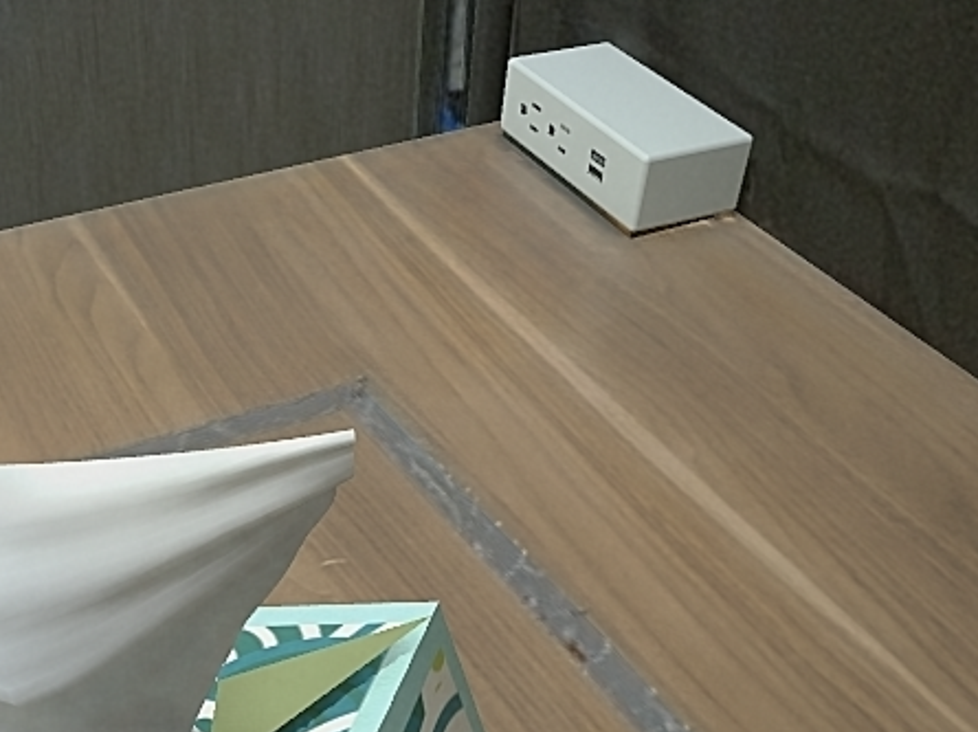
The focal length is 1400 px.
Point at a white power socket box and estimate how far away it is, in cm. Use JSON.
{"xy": [634, 179], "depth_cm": 74.4}
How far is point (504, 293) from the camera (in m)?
0.722
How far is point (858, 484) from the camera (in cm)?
61.0
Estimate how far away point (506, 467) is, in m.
0.617
